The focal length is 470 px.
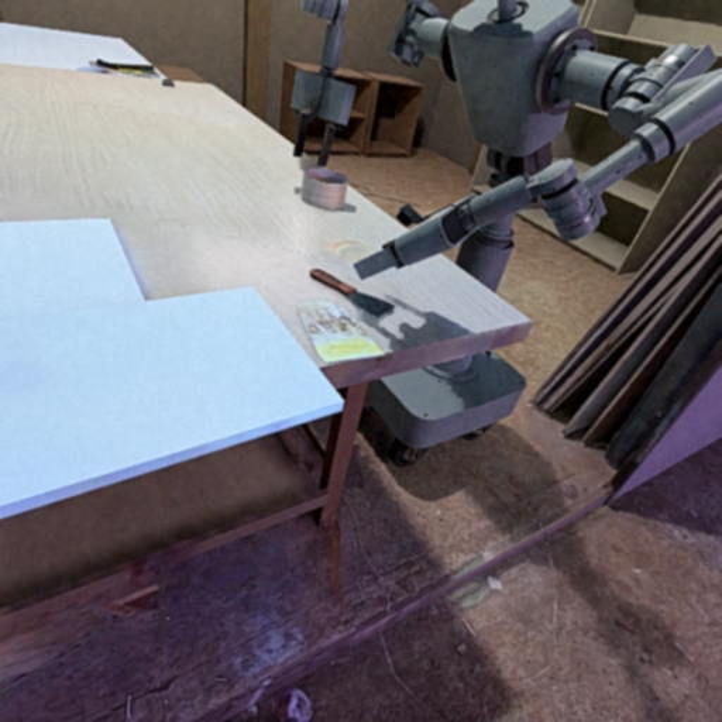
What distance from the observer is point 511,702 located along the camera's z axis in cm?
132.6

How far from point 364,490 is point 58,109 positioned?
1.58 metres

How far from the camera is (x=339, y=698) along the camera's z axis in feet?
4.14

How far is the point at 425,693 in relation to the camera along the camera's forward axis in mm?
1308

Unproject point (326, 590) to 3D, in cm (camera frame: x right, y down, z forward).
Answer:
(-10.2, 67.8, 138.2)

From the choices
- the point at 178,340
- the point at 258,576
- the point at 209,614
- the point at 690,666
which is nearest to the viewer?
the point at 178,340

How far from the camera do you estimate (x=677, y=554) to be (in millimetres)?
1836

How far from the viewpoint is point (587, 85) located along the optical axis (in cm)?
95.7

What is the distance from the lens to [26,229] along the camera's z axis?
2.609 ft

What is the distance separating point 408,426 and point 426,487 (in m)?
0.32

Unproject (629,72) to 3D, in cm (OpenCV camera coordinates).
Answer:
(51.8, -55.6, 90.0)

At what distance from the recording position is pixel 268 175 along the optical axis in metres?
1.29

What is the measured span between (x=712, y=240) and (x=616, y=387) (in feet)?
2.27

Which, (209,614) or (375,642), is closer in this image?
(209,614)

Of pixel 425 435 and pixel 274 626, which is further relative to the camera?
pixel 425 435

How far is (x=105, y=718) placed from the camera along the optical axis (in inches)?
41.94

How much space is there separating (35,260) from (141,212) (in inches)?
11.41
